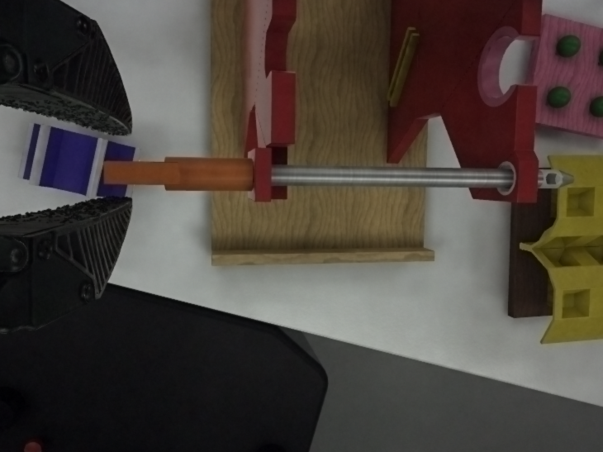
- depth to the spindle at pixel [367, 178]: 20.9 centimetres
- depth to pixel [563, 123]: 40.5 centimetres
- depth to pixel [38, 183]: 28.8 centimetres
- depth to pixel [388, 208]: 38.1 centimetres
- depth to pixel [552, 135]: 41.8 centimetres
- depth to pixel [382, 145]: 37.5 centimetres
